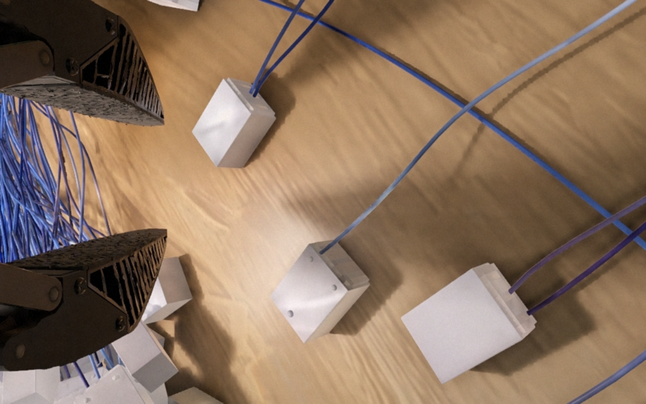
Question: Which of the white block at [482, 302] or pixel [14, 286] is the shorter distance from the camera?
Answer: Pixel [14, 286]

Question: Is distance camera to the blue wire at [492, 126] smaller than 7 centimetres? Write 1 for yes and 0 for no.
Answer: 0

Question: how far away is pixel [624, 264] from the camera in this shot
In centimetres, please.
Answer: 14.0 centimetres

